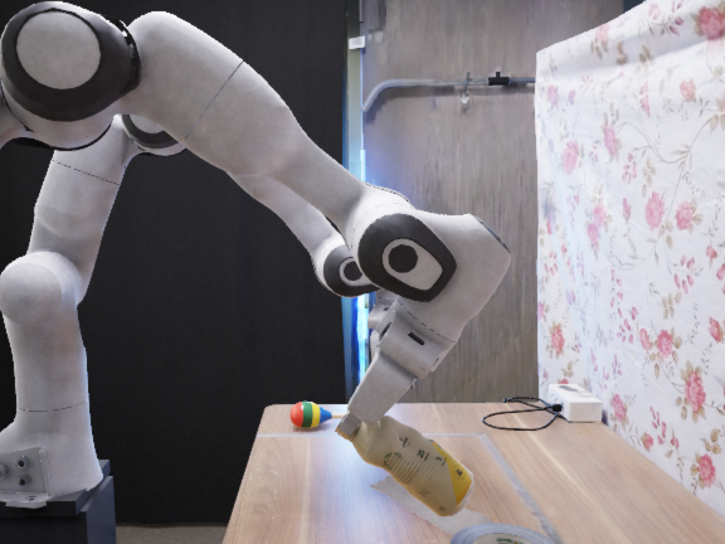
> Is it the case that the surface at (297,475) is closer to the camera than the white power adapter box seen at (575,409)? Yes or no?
Yes.
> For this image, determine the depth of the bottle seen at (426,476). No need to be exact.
Around 0.8 m.
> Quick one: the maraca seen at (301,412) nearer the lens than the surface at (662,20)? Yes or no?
No.
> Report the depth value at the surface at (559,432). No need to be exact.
Around 1.4 m.
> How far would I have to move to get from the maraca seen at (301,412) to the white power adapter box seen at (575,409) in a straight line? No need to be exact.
Around 0.6 m.
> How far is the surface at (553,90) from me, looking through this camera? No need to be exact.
Around 1.7 m.
